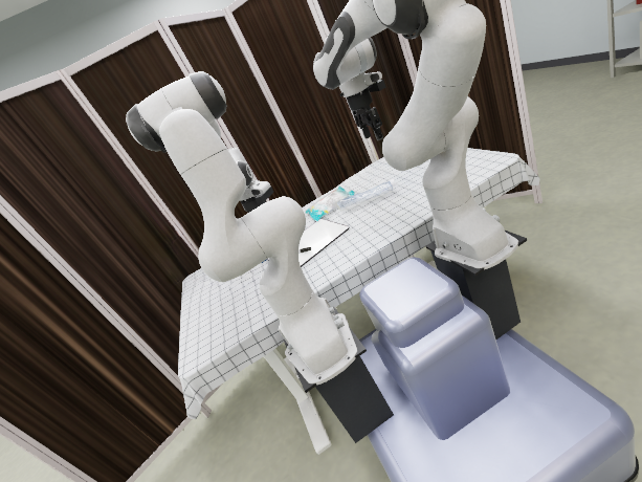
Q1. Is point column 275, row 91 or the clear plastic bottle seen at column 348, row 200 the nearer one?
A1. the clear plastic bottle seen at column 348, row 200

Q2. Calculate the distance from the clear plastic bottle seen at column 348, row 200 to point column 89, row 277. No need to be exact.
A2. 4 feet

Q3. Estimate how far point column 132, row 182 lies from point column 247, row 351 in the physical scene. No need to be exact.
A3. 3 feet

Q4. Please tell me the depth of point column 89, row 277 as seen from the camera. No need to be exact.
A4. 5 feet

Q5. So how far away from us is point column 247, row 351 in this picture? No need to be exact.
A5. 4 feet

